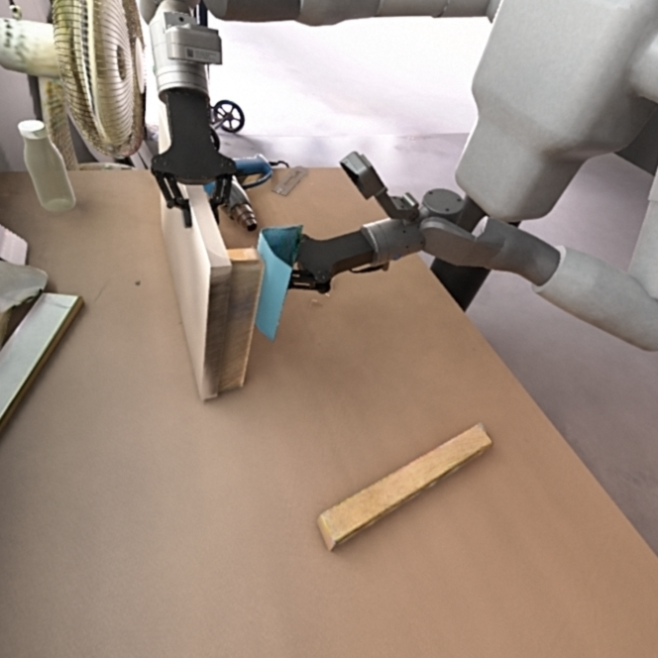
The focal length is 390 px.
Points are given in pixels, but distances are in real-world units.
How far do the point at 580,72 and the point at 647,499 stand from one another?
1.636 meters

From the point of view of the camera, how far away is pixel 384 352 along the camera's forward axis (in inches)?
26.15

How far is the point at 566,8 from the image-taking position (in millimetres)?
452

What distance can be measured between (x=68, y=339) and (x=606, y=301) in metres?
0.742

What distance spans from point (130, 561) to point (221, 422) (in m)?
0.163

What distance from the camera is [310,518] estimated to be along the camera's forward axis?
491 mm

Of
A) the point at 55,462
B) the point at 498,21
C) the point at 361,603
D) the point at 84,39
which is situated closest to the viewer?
the point at 361,603

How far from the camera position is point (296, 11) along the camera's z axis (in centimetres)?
48.5

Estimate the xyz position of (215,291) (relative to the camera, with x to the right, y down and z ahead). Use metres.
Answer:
(-0.114, -0.044, 0.404)

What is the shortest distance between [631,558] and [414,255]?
60.7cm

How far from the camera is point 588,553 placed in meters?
0.518

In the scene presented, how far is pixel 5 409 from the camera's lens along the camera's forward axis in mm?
492

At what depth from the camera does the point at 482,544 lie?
504 mm

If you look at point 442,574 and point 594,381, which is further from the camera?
point 594,381

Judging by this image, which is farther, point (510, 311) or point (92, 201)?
point (510, 311)

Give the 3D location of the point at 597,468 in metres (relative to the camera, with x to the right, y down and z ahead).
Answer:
(1.045, 0.515, 1.510)

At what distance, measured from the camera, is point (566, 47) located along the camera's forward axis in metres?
0.466

